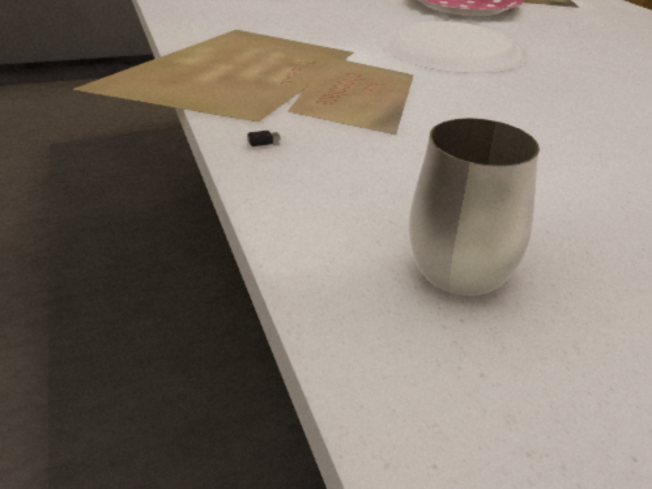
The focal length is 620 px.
[request] Give your best guess for how wide the metal mug at (x=457, y=181) is. In mm, please.
[reply] 82 millimeters
[request] What's the span of the metal mug at (x=457, y=181) along its longest direction? In mm, please.
[reply] 126 millimeters
[request] Compute the norm of the vector from the brown paper packet at (x=208, y=66) to the metal mug at (x=457, y=181). In mm, please.
[reply] 520 millimeters
[request] How far into the scene is the brown paper packet at (x=208, y=66), counting from the camera? In mm, please.
[reply] 805 millimeters
